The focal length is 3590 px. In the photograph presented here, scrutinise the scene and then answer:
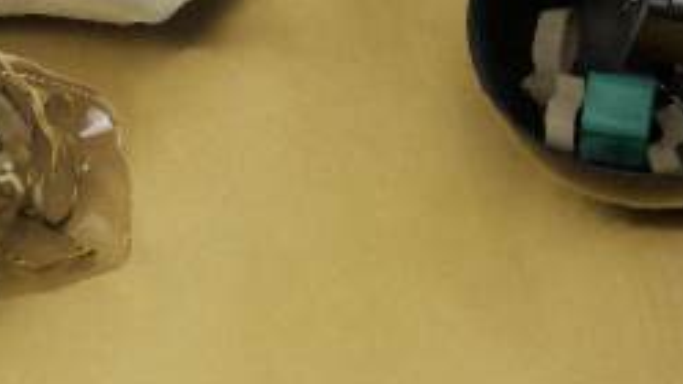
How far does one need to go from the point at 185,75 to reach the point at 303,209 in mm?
94

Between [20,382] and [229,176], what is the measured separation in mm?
139

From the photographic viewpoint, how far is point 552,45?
5.421ft

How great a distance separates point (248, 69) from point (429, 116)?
89 millimetres

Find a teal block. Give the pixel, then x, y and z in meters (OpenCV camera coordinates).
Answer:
(629, 133), at (0.130, -0.027, 1.621)

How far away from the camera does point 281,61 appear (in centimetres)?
168.6

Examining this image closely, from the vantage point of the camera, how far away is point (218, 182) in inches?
65.15

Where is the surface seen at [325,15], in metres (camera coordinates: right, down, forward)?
(-0.008, -0.084, 1.698)

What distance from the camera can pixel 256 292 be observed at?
162.4 centimetres

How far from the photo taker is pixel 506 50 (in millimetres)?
1650

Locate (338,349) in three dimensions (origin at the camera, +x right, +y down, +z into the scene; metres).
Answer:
(-0.001, 0.070, 1.607)

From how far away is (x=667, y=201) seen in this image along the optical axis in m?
1.592

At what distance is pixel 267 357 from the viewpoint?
1607 millimetres

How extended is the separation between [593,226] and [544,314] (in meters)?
0.050

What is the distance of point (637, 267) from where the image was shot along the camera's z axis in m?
1.619

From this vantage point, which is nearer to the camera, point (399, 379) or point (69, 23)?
point (399, 379)
